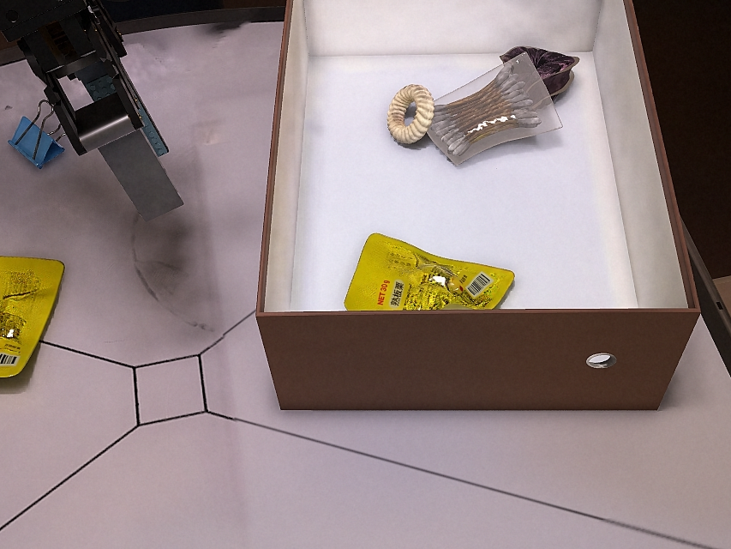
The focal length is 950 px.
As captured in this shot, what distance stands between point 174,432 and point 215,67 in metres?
0.345

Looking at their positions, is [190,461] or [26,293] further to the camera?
[26,293]

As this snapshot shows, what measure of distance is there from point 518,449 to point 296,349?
161 mm

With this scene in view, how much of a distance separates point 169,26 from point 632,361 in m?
0.523

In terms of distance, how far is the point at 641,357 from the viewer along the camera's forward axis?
561 mm

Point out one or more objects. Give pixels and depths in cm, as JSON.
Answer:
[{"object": "blue binder clip", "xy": [33, 151], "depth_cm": 76.6}, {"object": "cotton swab pack", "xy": [463, 115], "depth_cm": 73.0}, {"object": "cream hair tie", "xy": [427, 103], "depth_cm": 73.0}]

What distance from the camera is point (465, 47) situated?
31.75 inches

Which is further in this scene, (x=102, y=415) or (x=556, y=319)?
(x=102, y=415)

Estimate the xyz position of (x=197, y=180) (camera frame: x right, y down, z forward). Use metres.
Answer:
(-0.131, -0.073, 0.751)

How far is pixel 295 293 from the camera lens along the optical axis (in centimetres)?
67.8

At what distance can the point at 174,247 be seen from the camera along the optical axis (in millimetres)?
714

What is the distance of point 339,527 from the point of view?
583mm

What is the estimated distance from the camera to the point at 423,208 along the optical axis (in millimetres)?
720

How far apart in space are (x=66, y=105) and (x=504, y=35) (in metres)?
0.428

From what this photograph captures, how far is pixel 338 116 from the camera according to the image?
2.560 ft

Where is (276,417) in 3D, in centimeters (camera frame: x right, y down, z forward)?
(-5.8, 9.4, 62.8)

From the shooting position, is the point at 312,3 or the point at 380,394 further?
the point at 312,3

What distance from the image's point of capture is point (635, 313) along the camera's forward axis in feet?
1.711
